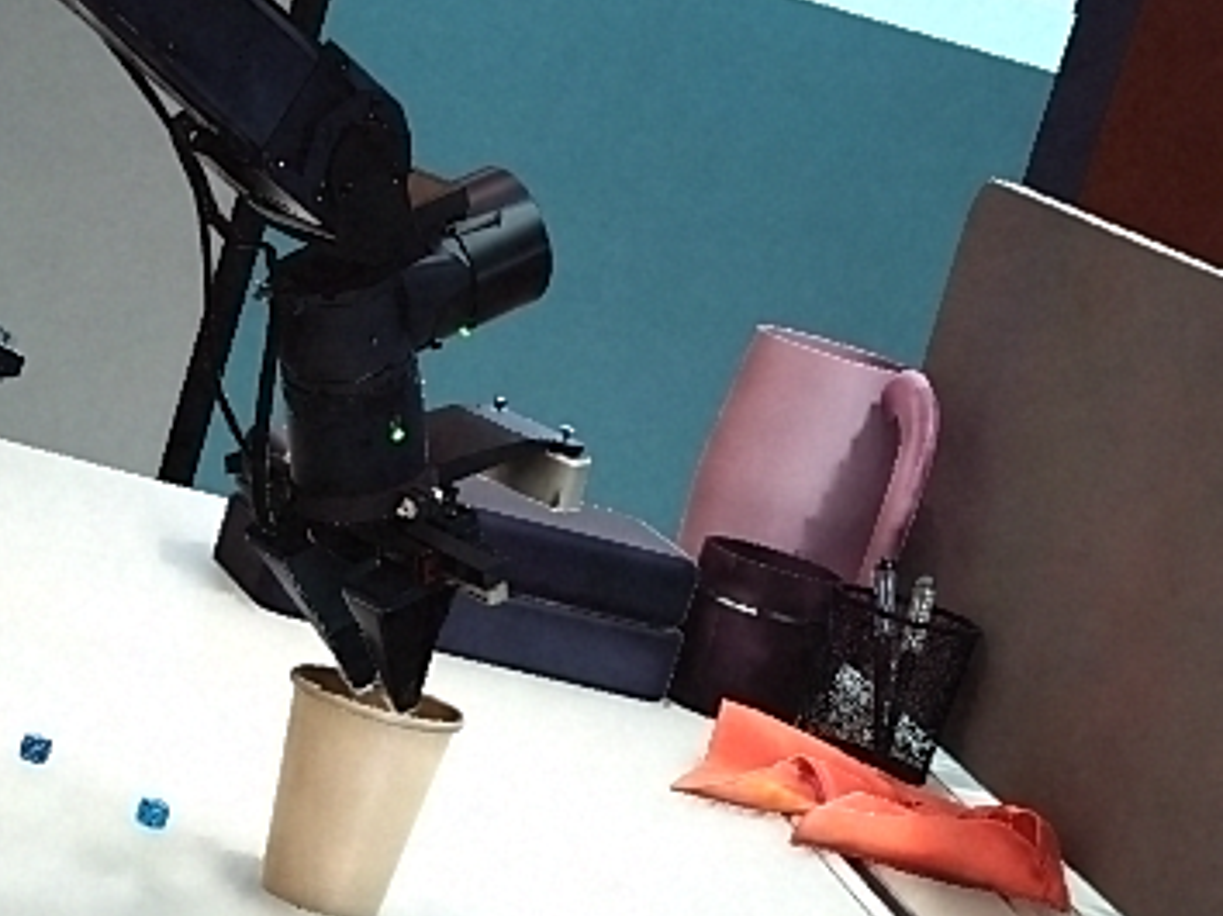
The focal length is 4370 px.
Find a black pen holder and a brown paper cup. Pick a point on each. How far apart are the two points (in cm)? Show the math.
Black pen holder: pixel (855, 751), depth ≈ 254.3 cm
Brown paper cup: pixel (343, 772), depth ≈ 183.6 cm
Offset in the image plane ≈ 29.8 cm
Depth offset = 254.3 - 183.6 = 70.7 cm
Distance = √(offset in the image plane² + depth offset²) = √(29.8² + 70.7²) = 76.7 cm
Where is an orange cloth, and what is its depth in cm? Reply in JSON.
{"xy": [910, 820], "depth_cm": 230.9}
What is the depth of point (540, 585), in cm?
255.1
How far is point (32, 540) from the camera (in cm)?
252.6
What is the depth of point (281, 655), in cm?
240.3
